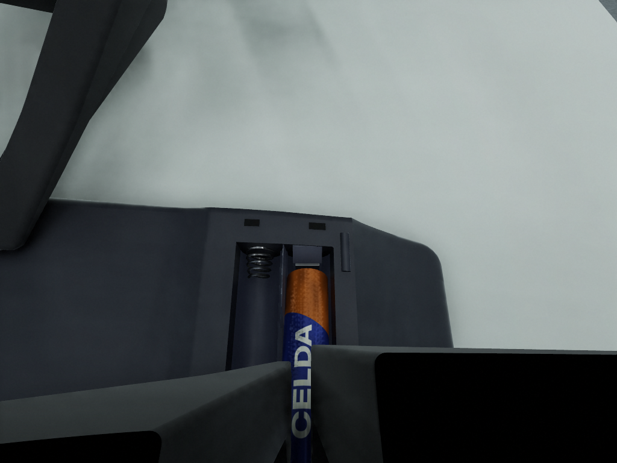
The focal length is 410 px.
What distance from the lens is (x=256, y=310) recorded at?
104 millimetres

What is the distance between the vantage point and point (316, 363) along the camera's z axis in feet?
0.159

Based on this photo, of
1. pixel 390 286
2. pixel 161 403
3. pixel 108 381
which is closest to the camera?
pixel 161 403

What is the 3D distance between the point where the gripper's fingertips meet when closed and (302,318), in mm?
19

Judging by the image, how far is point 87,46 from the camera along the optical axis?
84 millimetres

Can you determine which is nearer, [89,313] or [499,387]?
[499,387]

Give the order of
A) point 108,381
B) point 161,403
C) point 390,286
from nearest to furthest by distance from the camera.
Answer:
point 161,403
point 108,381
point 390,286

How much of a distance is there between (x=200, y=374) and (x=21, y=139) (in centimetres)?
6.3

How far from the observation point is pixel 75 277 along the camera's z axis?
0.316 feet

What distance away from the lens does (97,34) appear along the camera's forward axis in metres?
0.083

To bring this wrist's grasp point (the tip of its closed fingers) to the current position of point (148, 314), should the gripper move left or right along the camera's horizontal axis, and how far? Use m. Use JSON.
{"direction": "left", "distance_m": 0.035}

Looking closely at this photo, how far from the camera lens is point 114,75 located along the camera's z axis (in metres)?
0.104

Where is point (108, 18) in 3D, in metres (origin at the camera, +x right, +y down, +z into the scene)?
(-0.040, -0.042, 0.082)

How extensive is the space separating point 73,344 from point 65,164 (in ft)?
0.135

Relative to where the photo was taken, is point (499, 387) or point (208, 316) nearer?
point (499, 387)

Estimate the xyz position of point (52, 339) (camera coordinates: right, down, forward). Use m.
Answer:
(-0.056, 0.023, 0.090)

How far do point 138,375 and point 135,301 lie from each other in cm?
1.7

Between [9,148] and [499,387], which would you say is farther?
[9,148]

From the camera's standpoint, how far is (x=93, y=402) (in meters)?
0.023

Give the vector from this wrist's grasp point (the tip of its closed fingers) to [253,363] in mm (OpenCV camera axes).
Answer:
(-12, 3, 25)

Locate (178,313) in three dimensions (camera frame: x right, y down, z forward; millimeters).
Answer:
(-30, 19, 94)

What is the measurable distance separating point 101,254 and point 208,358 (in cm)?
3.7

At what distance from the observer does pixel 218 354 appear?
0.089 metres

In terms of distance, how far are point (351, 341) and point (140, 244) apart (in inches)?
2.21

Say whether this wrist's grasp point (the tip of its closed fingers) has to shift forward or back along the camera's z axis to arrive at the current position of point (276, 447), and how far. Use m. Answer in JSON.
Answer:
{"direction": "back", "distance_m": 0.027}

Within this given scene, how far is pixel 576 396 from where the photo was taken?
0.95 inches

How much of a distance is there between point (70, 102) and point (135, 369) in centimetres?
5.9
